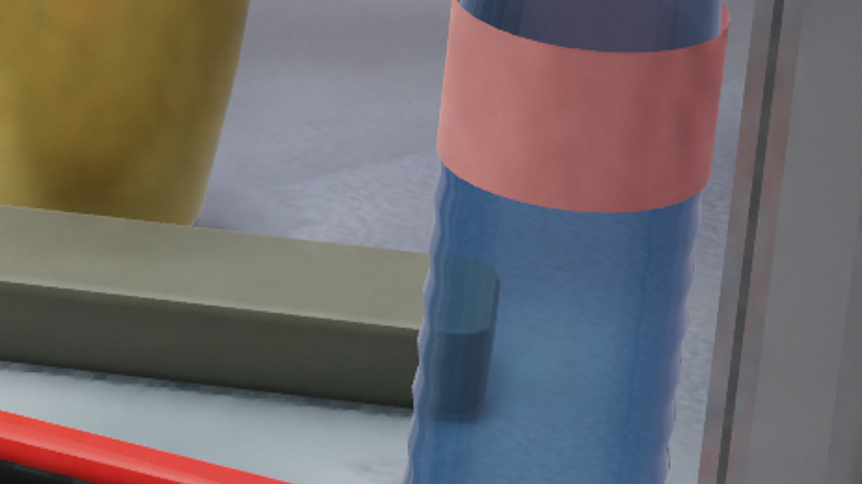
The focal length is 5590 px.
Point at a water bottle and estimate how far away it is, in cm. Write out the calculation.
Pixel: (529, 462)
Edge pixels: (424, 314), (682, 342)
Size in the image = √((682 − 424)² + (342 − 314)²) = 260 px
Physical size ≈ 5.8 cm
Depth = focal length × physical size / size in the image = 5590 × 5.8 / 260 = 124.7 cm
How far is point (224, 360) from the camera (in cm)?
139.0
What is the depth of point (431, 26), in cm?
164.7
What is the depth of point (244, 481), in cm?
130.1
